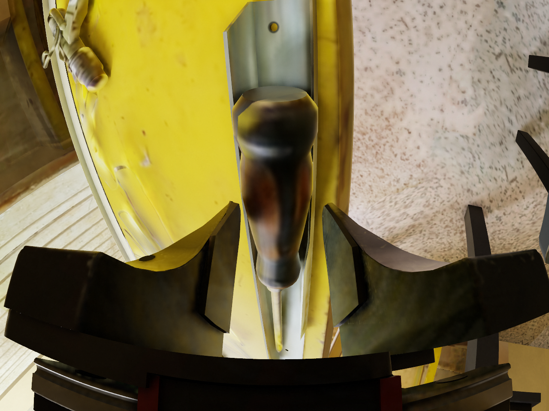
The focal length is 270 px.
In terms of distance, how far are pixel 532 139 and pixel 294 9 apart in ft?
2.004

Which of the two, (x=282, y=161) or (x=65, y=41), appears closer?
(x=282, y=161)

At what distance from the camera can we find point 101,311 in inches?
1.26

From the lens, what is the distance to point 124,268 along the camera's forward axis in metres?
0.039

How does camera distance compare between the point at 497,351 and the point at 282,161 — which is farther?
the point at 497,351

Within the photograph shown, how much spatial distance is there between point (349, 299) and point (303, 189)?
0.185ft

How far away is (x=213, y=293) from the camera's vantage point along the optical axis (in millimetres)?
89

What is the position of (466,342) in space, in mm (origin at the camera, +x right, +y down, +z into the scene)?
(535, 383, 554)

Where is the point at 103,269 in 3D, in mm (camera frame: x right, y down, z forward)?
(-25, 9, 33)

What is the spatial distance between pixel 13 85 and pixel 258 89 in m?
1.344

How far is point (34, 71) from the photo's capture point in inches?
21.63

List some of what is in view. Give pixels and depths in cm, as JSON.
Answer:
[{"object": "long pale metal strip", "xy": [110, 217], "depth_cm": 35.9}, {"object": "metal fitting", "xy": [70, 45], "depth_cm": 16.9}, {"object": "dark-handled screwdriver", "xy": [276, 205], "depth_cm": 12.6}]

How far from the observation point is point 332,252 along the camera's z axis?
12.1 cm

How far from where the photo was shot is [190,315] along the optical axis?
2.82 inches

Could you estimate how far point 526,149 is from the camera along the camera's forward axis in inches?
14.85

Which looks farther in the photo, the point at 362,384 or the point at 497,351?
the point at 497,351

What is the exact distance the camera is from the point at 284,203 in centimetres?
12.6

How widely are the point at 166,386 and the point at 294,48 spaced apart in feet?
0.436
